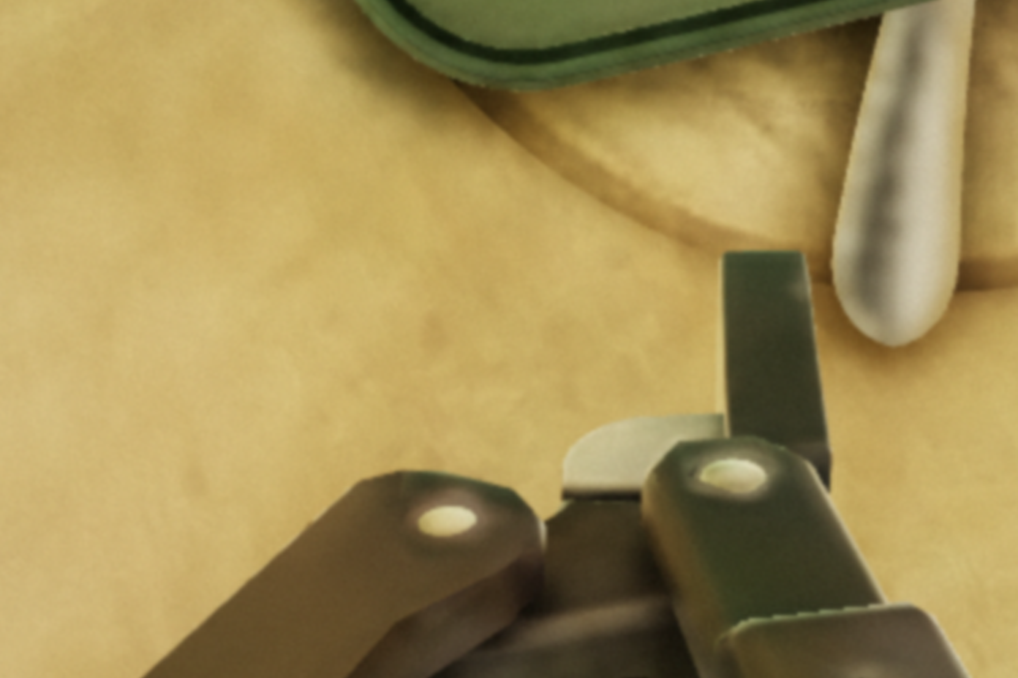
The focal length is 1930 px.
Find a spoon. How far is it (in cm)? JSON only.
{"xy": [915, 50], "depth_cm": 21.8}
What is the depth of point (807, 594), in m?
0.113
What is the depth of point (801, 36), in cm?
22.6
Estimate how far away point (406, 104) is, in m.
0.221
